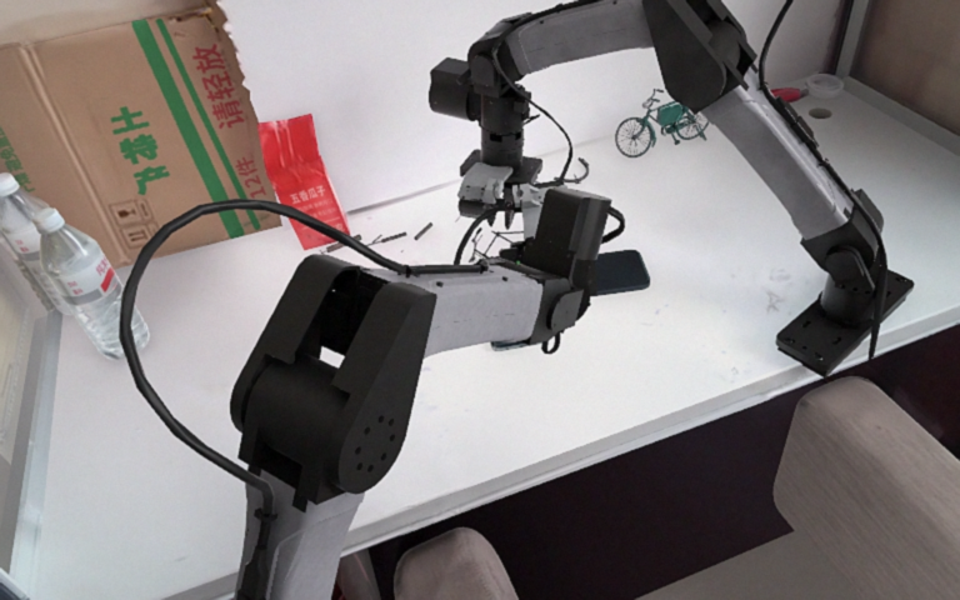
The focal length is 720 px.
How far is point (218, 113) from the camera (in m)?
1.068
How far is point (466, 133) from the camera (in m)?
1.173
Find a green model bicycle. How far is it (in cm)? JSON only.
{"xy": [669, 119], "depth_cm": 120.0}
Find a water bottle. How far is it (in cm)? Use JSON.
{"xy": [66, 253], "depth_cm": 88.5}
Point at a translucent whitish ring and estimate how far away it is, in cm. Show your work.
Location: (823, 85)
Edges: (805, 86), (843, 86)
Size in the image = 843 - 805 = 38 px
Actual size ≈ 6.4 cm
Depth = focal length * actual size / size in the image = 720 * 6.4 / 38 = 121.3 cm
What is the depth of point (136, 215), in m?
1.119
